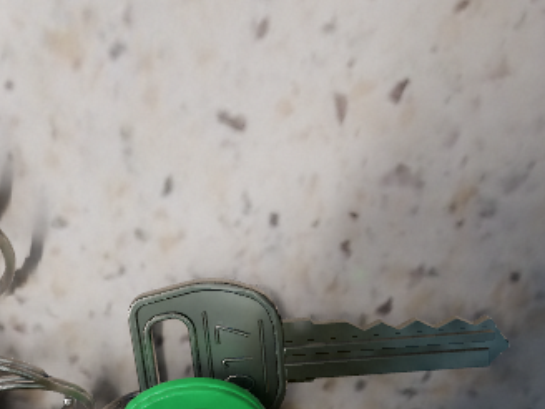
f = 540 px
Checking: how far is point 183,27 from point 223,265 (m)?
0.033 m

Checking: how far is point 12,178 from point 133,113 (m)?
0.020 m

Checking: how far is point 132,93 from point 454,368 (m)?
0.061 m

depth from camera for point 454,368
(Unit: m)
0.084 m

